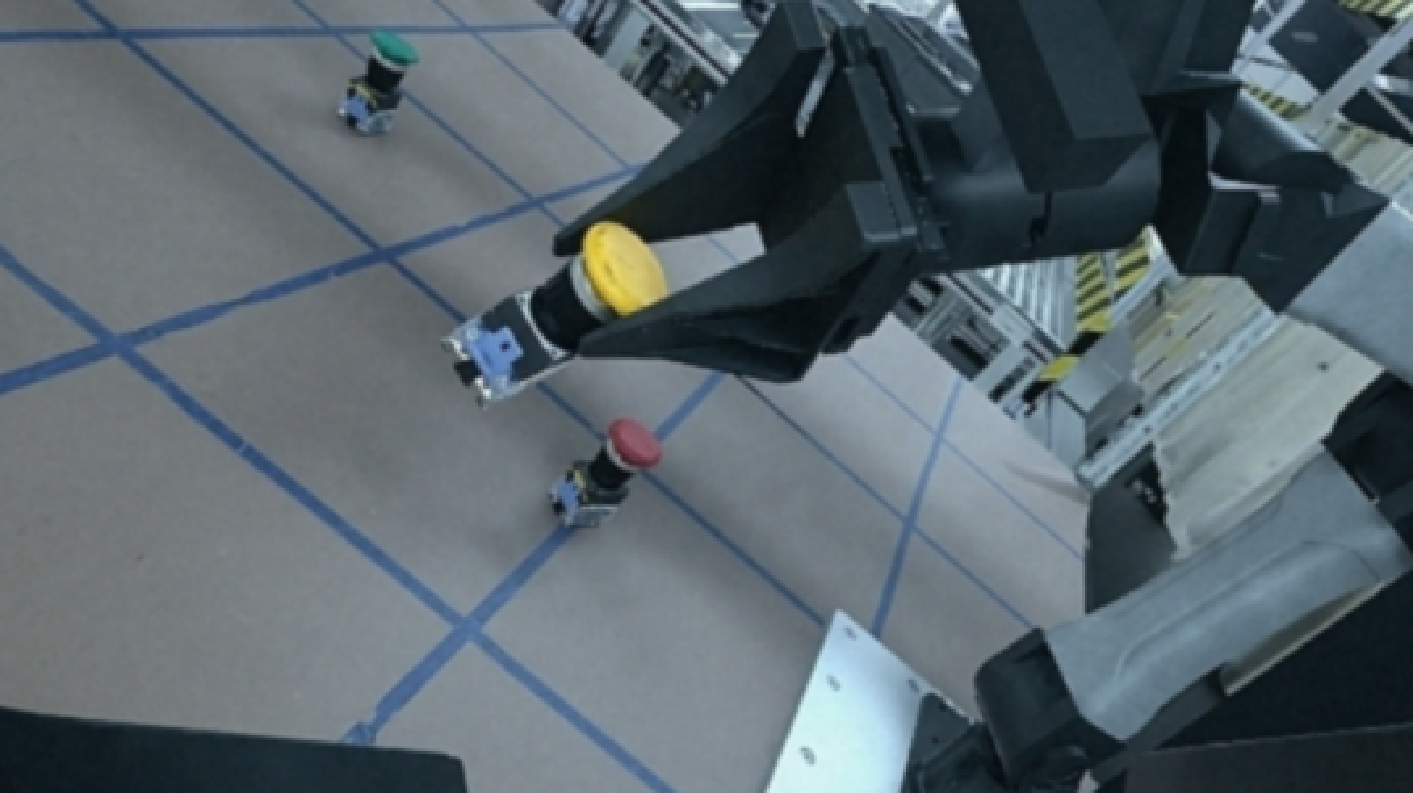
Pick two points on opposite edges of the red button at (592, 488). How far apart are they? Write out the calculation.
Actual span ~ 8.5 cm
Opposite edges: (562, 519), (650, 431)
Apparent span = sqrt((650 - 562)**2 + (519 - 431)**2) = 124 px
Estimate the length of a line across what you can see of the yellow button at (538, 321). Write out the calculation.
Actual span ~ 8.5 cm
Opposite edges: (459, 376), (648, 248)
Apparent span = sqrt((648 - 459)**2 + (376 - 248)**2) = 228 px
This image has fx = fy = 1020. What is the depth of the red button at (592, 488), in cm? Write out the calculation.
Distance = focal length * actual span / apparent span = 1020 * 8.5 / 124 = 69.9 cm
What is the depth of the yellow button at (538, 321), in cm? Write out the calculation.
Distance = focal length * actual span / apparent span = 1020 * 8.5 / 228 = 38.0 cm
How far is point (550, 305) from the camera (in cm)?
35.5
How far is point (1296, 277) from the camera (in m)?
0.394
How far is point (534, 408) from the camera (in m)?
0.750
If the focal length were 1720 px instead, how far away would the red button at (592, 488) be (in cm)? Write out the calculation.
Distance = focal length * actual span / apparent span = 1720 * 8.5 / 124 = 117.9 cm
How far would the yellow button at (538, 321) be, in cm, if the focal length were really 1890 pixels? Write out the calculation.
Distance = focal length * actual span / apparent span = 1890 * 8.5 / 228 = 70.5 cm
